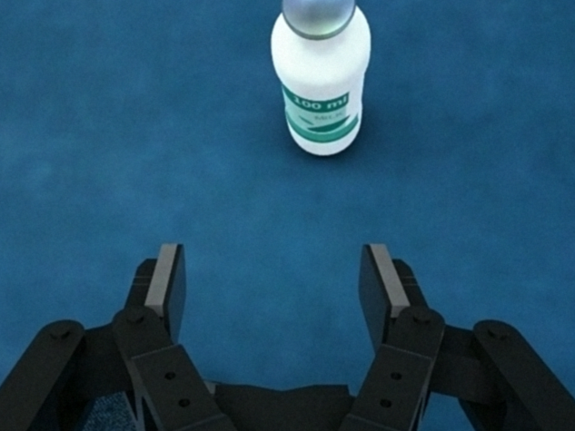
does the camera sit more than 600 millimetres from the spot at pixel (345, 145) -> no
Which of the spot at pixel (277, 300) or the spot at pixel (92, 352) is the shorter distance from the camera? -> spot at pixel (92, 352)
Guess how far the spot at pixel (523, 378) is from the lens. Give it in mm. -> 140
Seen from the camera, which is farther off, the spot at pixel (400, 275) or the spot at pixel (448, 228)? -> spot at pixel (448, 228)
The spot at pixel (343, 70) is how far from the camera, in mm? -> 216
